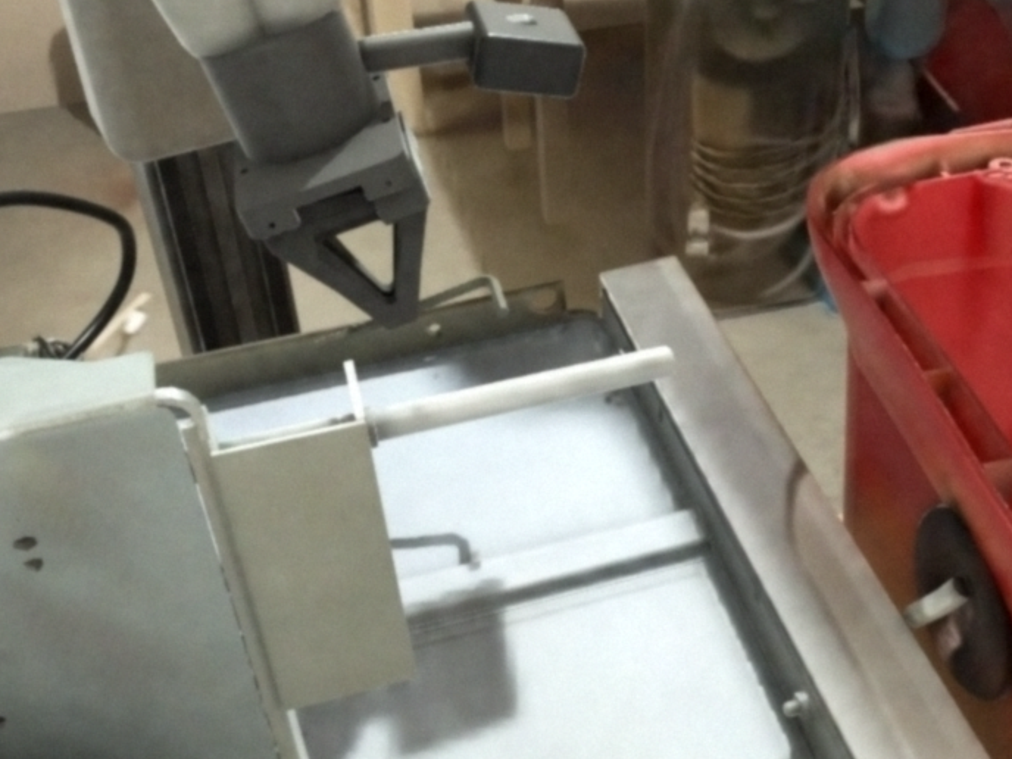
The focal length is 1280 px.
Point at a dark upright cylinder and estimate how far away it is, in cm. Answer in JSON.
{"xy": [711, 37], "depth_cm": 198.9}
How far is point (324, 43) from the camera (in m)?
0.464
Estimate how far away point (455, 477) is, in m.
0.600
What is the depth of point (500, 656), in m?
0.517
